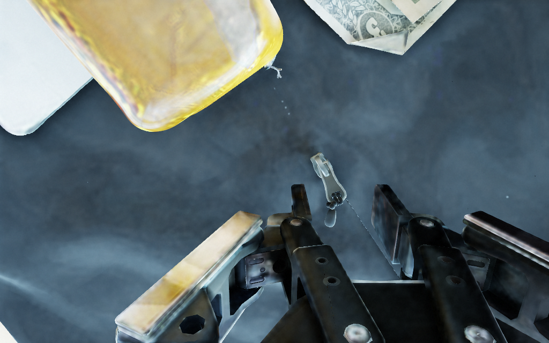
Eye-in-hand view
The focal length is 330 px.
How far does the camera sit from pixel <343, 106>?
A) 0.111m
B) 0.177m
B

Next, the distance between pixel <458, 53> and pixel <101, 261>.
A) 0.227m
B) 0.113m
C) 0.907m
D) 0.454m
A

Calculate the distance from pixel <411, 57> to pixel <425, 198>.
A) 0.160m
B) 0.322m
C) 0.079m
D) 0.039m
C

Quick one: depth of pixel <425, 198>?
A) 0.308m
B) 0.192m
B

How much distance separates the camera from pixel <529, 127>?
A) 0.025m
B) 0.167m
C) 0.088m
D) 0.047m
B

